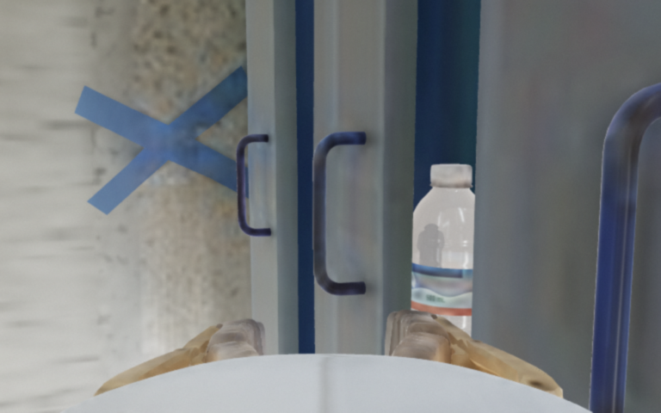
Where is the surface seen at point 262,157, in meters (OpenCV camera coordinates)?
(-0.068, -0.048, 0.659)

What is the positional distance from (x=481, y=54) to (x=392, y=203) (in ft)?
0.410

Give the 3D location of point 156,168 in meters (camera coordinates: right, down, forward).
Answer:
(-0.209, -0.046, 0.800)

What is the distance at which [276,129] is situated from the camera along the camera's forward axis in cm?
59.7

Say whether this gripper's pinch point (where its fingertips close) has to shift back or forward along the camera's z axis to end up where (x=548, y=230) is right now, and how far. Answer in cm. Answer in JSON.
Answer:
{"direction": "forward", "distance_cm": 2.0}

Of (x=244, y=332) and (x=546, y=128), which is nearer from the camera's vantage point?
(x=244, y=332)

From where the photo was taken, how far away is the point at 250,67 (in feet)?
2.301

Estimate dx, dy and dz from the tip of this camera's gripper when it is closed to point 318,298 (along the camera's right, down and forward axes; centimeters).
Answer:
(-0.8, 2.3, 29.0)

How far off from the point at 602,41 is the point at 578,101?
1.9cm

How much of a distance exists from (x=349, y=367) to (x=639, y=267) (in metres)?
0.137

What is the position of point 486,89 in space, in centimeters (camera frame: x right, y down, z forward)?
(6.0, -4.5, 25.8)

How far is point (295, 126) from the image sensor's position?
60.2cm

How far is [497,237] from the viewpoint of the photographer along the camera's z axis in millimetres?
253

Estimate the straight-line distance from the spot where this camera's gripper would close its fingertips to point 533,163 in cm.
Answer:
9.6

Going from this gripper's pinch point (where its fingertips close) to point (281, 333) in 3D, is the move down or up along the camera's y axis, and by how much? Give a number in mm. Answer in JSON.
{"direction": "down", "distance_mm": 73}

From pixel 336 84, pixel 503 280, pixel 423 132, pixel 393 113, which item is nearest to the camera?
pixel 503 280

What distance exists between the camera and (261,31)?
2.104 feet

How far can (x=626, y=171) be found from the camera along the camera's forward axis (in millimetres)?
149

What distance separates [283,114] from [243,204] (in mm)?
94

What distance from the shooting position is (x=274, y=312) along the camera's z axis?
0.634 m

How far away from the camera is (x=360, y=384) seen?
0.072m

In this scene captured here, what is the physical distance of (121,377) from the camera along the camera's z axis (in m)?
0.125

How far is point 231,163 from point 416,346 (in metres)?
0.710

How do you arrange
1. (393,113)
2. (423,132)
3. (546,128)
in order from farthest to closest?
1. (423,132)
2. (393,113)
3. (546,128)
